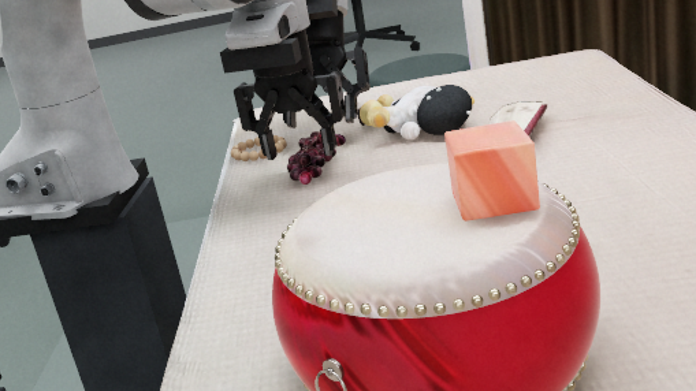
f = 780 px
the orange red block at (487, 167) camera distance (inches): 21
measured depth of the drum at (512, 321) (inches): 19
the surface at (204, 384) observed depth (inches): 25
the orange red block at (487, 167) ↔ the drum at (512, 321) distance (inches): 4
the surface at (203, 263) vs the surface at (618, 85) farther: surface at (618, 85)
the surface at (554, 111) z-depth (inches): 43
range to the surface at (30, 112) (inches): 39
the surface at (554, 111) → the surface at (610, 71) length (inches): 7
